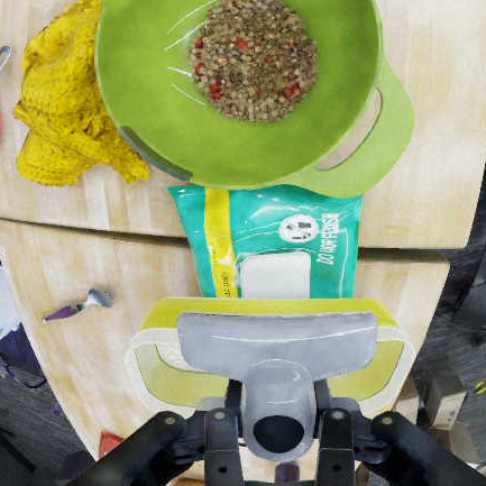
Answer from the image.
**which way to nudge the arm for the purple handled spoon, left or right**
Left

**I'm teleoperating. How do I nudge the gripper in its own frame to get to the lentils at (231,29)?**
Left 3.7 centimetres, up 21.8 centimetres and forward 11.6 centimetres

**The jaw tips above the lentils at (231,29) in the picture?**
No

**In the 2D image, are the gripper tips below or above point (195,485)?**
Above

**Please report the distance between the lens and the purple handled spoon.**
34.9 centimetres

